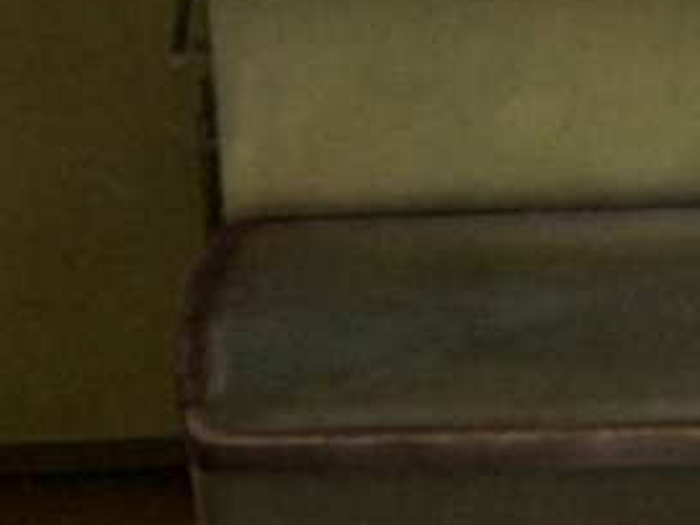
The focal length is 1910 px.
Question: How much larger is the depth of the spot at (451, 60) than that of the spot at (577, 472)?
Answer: 0.154 m

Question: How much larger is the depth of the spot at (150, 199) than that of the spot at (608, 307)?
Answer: 0.767 m

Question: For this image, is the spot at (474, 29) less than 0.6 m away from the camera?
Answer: no

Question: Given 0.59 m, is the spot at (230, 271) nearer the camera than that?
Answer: no

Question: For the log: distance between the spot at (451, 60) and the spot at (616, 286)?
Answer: 0.172 m

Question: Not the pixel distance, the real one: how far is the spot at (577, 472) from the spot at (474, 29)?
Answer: 0.292 m

